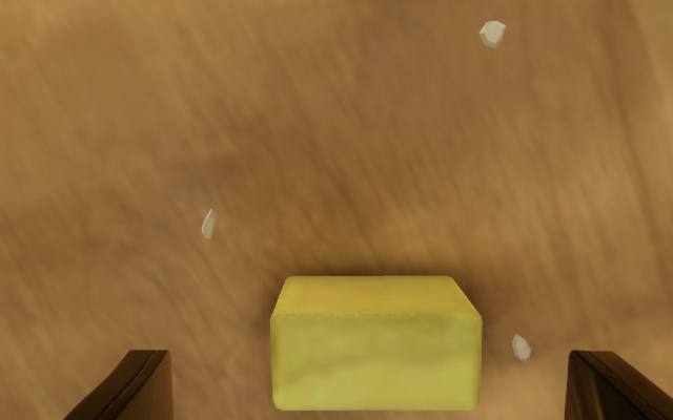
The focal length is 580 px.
What's the camera's distance to the yellow block @ [314, 334]? About 10.2 cm.
In this picture, how far from the camera is the surface at [62, 141]? About 12.6 cm.
Find the real distance, not the image one, between the surface at [83, 148] and the surface at [349, 328]. About 7.1 cm.
the surface at [349, 328] further than 20 cm from cam
Yes or no? No.
How far away from the viewer does the surface at [539, 211] sit? About 12.8 cm.
The surface at [363, 108] — depth? About 12.5 cm.
Are the camera and the surface at [290, 254] separated by more than 8 cm? Yes or no? Yes.
camera to the surface at [208, 383] distance pls About 13.5 cm.
